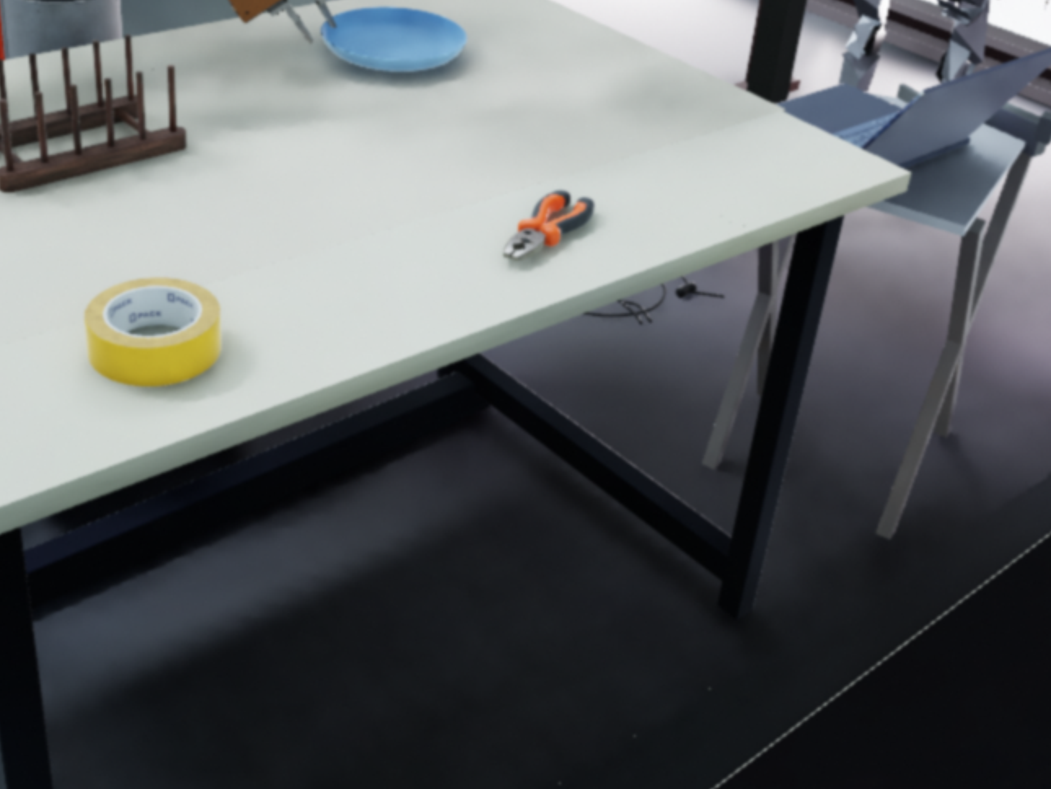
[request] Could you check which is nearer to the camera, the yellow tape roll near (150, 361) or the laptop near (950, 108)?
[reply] the yellow tape roll
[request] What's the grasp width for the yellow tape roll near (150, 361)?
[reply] approximately 0.11 metres
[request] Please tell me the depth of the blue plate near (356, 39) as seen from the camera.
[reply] approximately 1.84 metres
